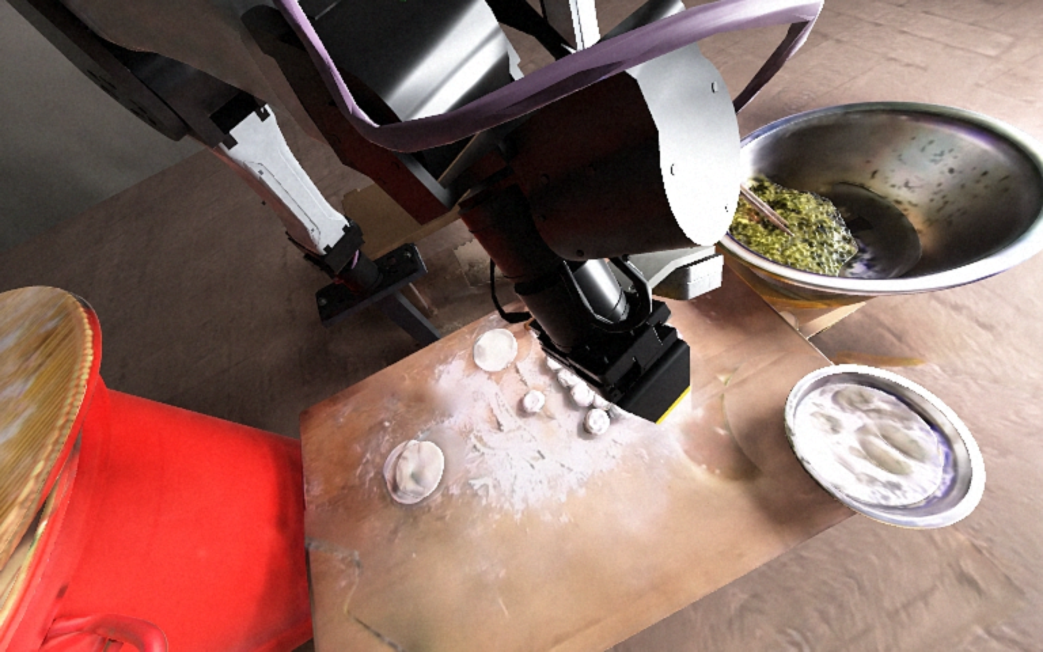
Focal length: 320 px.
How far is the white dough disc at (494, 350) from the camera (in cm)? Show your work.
True size ≈ 7.1 cm
Edges: (472, 350), (517, 350)
Size in the image = 517 − 472 = 45 px
Distance = focal length × true size / size in the image = 320 × 7.1 / 45 = 50.5 cm
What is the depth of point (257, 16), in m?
0.11
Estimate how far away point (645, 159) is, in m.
0.09
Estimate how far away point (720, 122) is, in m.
0.11
